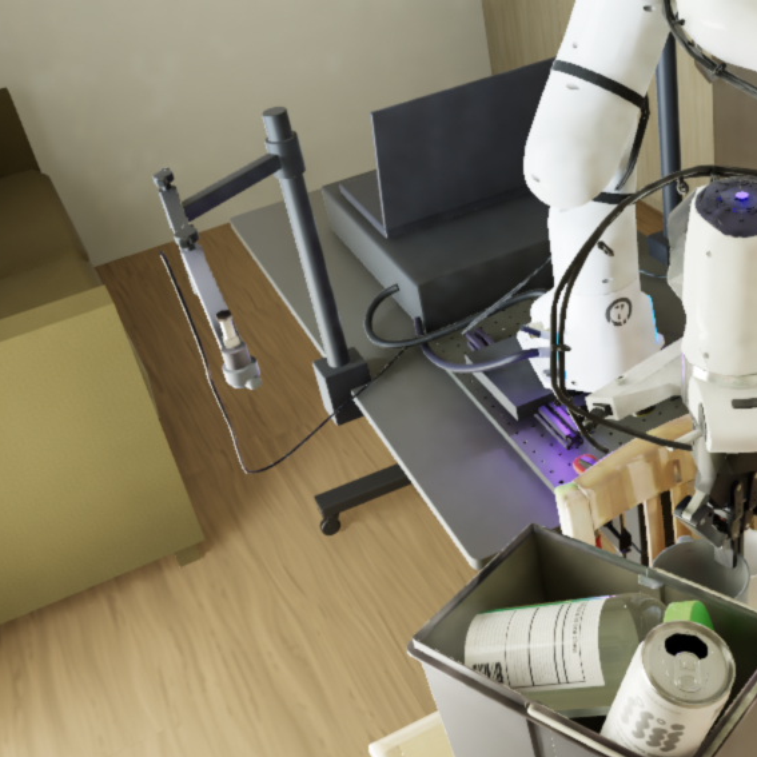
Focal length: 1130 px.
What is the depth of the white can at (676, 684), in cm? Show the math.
Real size ≈ 8.8 cm
Endpoints: (641, 755), (706, 626)
Size in pixels = √((706 - 641)² + (755 - 626)²) = 144 px
Distance = focal length · real size / size in pixels = 1130 · 8.8 / 144 = 69.1 cm
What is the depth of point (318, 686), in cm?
226.5
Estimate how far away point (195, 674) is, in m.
2.34
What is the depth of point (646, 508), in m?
1.34
